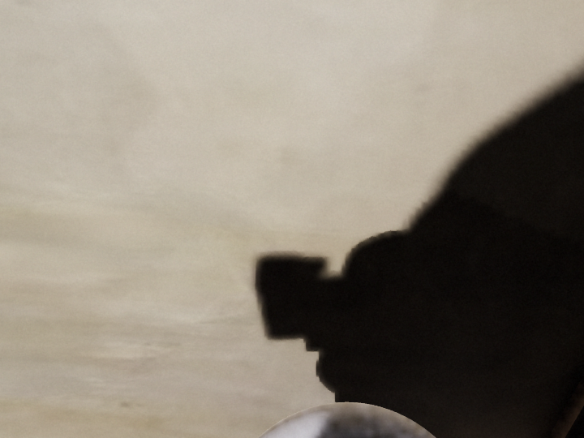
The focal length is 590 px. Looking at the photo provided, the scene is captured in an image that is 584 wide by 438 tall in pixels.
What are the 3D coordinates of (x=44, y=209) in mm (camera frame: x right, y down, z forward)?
(-79, -3, 195)

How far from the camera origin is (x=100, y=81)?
0.170 m

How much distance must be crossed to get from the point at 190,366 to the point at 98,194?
3.23 inches

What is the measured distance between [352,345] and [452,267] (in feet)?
0.167

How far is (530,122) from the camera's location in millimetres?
171

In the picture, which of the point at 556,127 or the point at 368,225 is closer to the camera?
the point at 556,127

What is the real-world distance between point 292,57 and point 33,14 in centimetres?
6.8

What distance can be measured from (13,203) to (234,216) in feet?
0.228

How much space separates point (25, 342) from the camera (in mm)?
231

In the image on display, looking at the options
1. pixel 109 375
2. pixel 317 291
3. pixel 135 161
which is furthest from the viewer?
pixel 109 375

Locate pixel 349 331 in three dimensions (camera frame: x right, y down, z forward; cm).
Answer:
(2.2, 4.2, 22.2)

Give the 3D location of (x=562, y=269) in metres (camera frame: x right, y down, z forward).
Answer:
(0.095, 0.018, 0.202)

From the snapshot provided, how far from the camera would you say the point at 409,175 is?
0.600 feet

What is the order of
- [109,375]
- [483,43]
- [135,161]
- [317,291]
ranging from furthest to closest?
[109,375]
[317,291]
[135,161]
[483,43]

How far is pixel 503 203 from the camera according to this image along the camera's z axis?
0.615 ft

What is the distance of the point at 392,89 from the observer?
6.58 inches

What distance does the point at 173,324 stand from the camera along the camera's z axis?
0.223 metres

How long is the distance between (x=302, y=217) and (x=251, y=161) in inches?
1.02

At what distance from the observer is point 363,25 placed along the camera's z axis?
0.157 metres

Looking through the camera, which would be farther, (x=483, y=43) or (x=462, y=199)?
(x=462, y=199)

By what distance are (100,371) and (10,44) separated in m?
0.130

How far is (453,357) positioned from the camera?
0.229 meters

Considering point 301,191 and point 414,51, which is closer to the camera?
point 414,51
